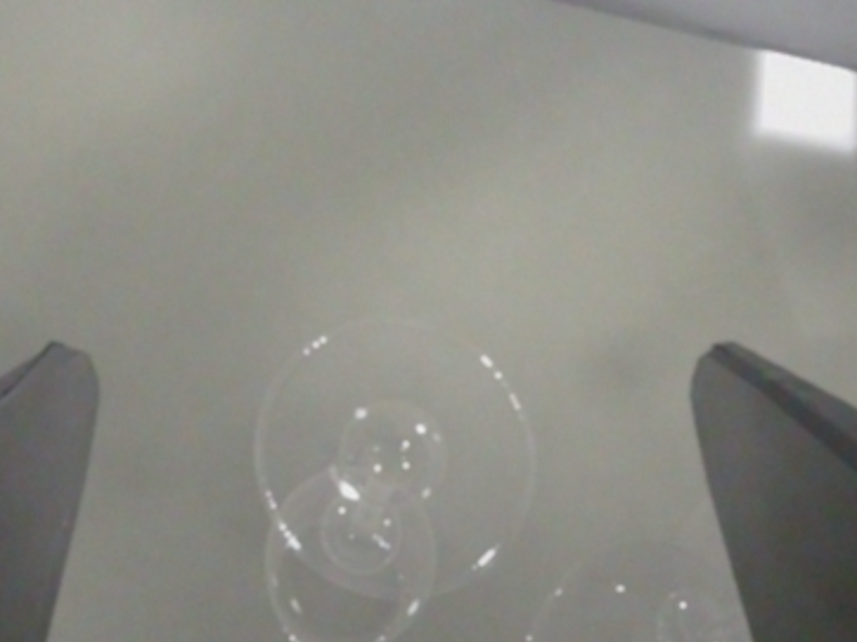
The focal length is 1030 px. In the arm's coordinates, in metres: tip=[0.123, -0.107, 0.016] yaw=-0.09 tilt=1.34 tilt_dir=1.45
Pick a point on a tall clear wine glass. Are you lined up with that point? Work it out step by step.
Tall clear wine glass: at (441, 441)
Going straight down, the gripper lands at: (346, 469)
Offset right in the picture ≈ 0.020 m
Offset up in the picture ≈ 0.006 m
Picture right, in the arm's axes = (cos(yaw), sin(yaw)) = (cos(-0.09), sin(-0.09)) = (0.996, -0.090)
Picture up, in the arm's axes = (-sin(yaw), cos(yaw)) = (0.090, 0.996)
Move = offset right × picture right + offset up × picture up = 0.020 × (0.996, -0.090) + 0.006 × (0.090, 0.996) = (0.020, 0.004) m
Target = tip + move = (0.123, -0.107) + (0.020, 0.004) = (0.143, -0.103) m
Length of the move = √(0.020² + 0.004²) = 0.02040 m
Lined up (within 0.02 m)? 0.02040 ≥ 0.02, so no
